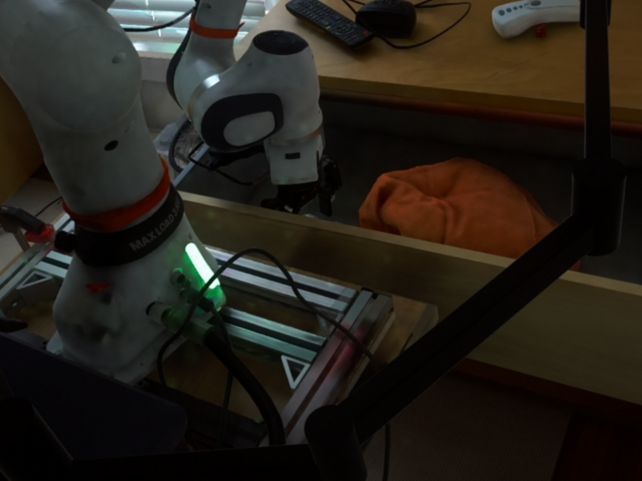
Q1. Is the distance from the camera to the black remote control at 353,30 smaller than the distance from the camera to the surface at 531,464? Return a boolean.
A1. true

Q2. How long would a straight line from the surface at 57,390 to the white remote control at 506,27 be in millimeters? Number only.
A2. 853

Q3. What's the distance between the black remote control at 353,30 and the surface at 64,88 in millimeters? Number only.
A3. 716

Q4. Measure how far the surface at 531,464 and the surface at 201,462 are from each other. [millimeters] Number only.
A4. 1228

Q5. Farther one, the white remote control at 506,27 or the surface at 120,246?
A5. white remote control at 506,27

